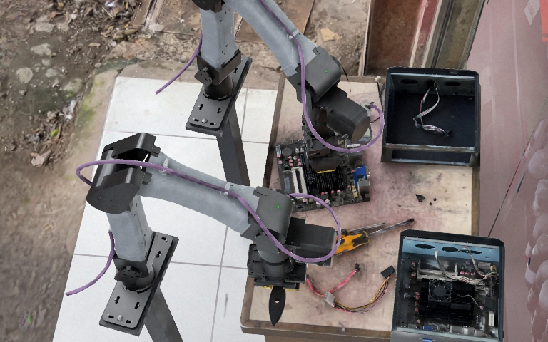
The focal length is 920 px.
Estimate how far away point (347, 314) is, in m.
1.696
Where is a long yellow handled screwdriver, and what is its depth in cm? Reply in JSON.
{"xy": [355, 240], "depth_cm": 174.7}
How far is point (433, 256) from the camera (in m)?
1.742
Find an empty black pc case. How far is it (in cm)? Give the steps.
Pixel: (429, 125)
Edges: (429, 164), (434, 68)
Size in the image = √((434 - 429)² + (164 - 68)²) = 96 px
Real size ≈ 20.6 cm
Distance = focal length · real size / size in the image = 920 · 20.6 / 96 = 197.4 cm
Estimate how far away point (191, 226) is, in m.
2.518
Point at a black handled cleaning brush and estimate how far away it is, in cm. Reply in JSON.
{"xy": [275, 308], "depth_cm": 159.9}
